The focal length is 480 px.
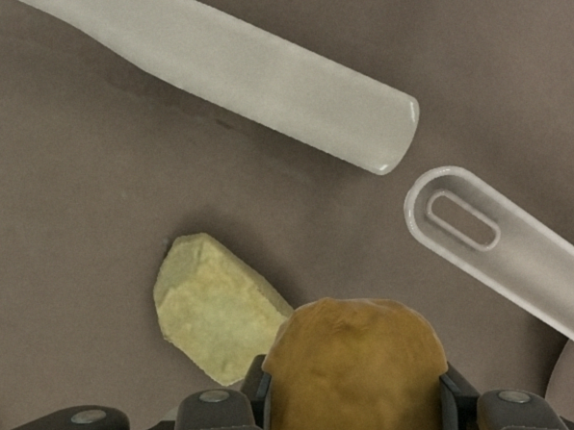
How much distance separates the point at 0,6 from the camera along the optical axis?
0.26 m

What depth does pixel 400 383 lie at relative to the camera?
0.09m

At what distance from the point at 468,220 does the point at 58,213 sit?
0.23 meters

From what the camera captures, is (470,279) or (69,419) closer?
(69,419)

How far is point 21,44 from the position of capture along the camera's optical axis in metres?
0.26

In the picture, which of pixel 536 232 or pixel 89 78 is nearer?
pixel 536 232

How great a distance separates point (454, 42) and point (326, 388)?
210 millimetres

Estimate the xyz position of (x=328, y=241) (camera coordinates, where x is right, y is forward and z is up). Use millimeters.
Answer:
(24, 265, -15)

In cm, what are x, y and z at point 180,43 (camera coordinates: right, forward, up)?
(-4.5, 20.0, 7.2)

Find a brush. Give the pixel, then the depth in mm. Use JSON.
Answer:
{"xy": [209, 55], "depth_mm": 200}

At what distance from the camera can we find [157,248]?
27.2 cm

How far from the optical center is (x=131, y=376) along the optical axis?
286 millimetres

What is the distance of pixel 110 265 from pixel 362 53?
18.2 cm

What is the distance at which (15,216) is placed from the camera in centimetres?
27.4

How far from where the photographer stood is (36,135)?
0.27 m

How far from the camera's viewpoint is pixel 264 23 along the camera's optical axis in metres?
0.25

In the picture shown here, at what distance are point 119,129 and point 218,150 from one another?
0.05 metres

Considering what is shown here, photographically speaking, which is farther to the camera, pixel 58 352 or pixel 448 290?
pixel 58 352
